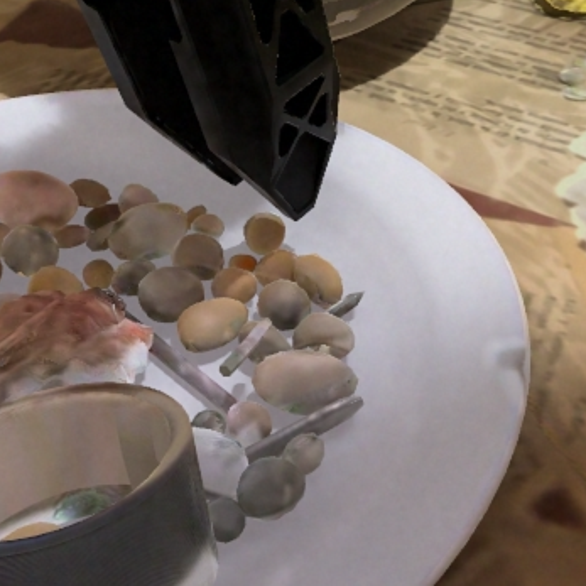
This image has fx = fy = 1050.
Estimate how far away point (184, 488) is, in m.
0.143
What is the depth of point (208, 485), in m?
0.169
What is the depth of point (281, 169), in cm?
19.9
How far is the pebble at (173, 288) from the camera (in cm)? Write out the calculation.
True size ~ 1.2 cm
Edge pixels: (143, 311), (193, 273)
Apparent size = sqrt((193 - 143)**2 + (311 - 273)**2) = 63 px
Distance from the camera = focal length * true size / apparent size = 1050 * 1.2 / 63 = 20.0 cm
